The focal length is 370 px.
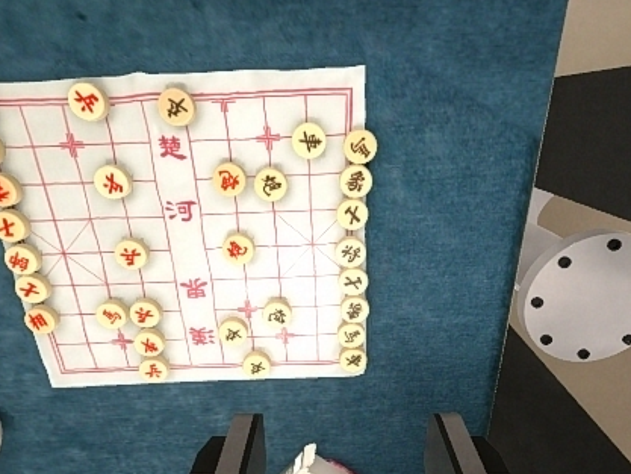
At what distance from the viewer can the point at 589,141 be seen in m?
0.407

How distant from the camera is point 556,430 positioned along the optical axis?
21.84 inches

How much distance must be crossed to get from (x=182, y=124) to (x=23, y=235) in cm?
16.1

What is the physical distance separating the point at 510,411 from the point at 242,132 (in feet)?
1.982

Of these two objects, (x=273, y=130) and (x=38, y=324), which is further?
(x=38, y=324)

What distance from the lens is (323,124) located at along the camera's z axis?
0.927 feet

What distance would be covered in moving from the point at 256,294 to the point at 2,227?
0.205m

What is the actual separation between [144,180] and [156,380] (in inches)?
7.22

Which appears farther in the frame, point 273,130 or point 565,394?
point 565,394

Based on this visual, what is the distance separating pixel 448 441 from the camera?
3.34 inches

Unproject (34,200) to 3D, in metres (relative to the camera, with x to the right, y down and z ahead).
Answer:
(-0.224, -0.028, 0.305)

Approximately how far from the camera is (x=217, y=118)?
11.12 inches

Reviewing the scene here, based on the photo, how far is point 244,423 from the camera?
91mm

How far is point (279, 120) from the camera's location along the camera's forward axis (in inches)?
11.10

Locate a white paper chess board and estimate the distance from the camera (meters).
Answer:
[49,162], 0.296 meters

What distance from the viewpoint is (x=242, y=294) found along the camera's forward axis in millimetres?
328

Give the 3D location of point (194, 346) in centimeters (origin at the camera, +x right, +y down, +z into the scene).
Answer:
(-11.2, 10.1, 34.5)

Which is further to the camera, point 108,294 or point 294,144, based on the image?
point 108,294
